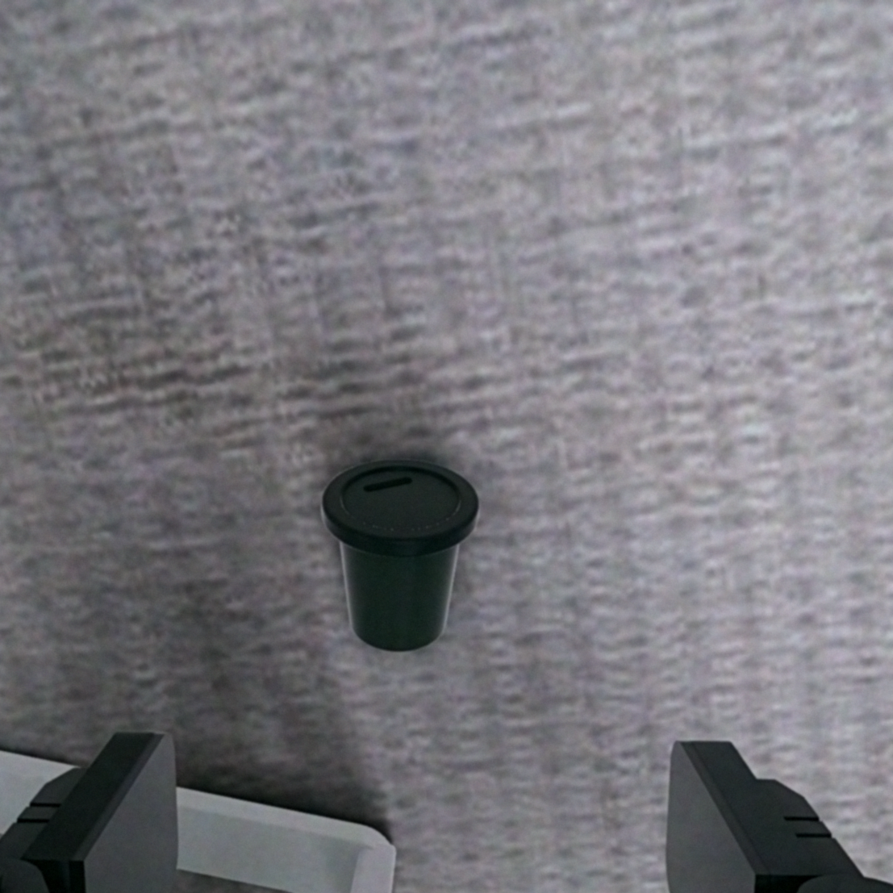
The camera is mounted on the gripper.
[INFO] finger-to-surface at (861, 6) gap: 15.2 cm.
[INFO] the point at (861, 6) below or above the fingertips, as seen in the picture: Above.
